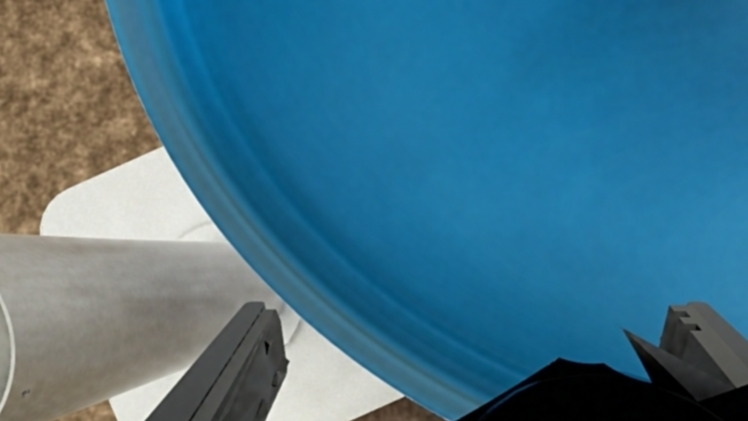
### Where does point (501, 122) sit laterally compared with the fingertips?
Right by 2.0 centimeters.

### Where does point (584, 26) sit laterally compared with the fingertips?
Right by 5.7 centimeters.

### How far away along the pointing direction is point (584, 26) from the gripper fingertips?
Around 16.4 centimeters.

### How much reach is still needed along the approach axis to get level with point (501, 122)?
Around 15.1 centimeters.

